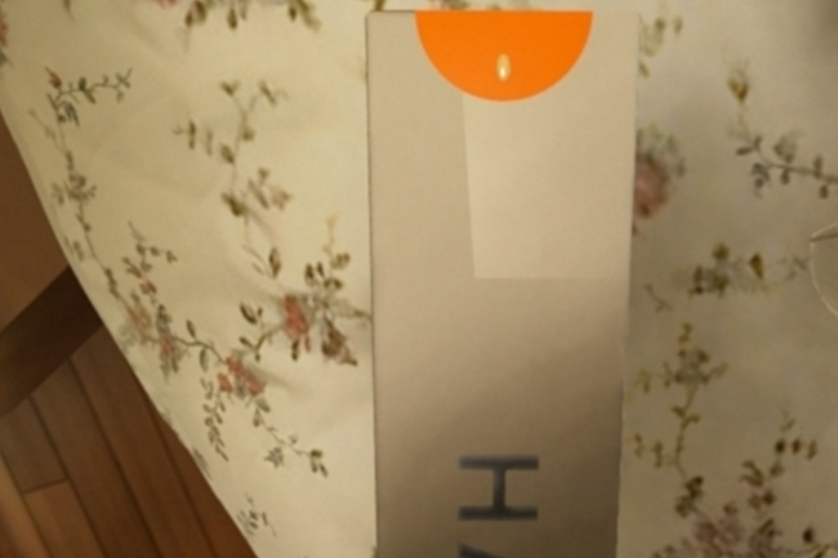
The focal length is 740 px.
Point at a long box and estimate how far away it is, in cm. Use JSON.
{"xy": [539, 339], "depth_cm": 9.8}
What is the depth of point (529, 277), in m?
0.096
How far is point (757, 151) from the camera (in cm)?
32.9
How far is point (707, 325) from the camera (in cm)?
34.8
